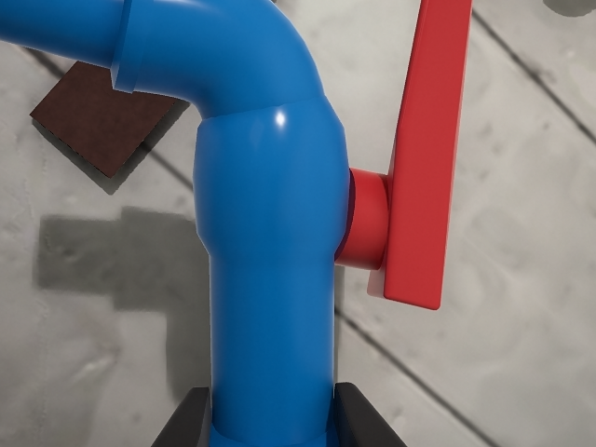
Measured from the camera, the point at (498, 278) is 18 cm away.
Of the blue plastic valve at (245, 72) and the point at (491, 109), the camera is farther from the point at (491, 109).
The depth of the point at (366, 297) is 17 cm.
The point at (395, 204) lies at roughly 10 cm from the camera.
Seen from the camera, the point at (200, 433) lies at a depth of 9 cm.
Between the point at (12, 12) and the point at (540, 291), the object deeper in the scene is the point at (540, 291).
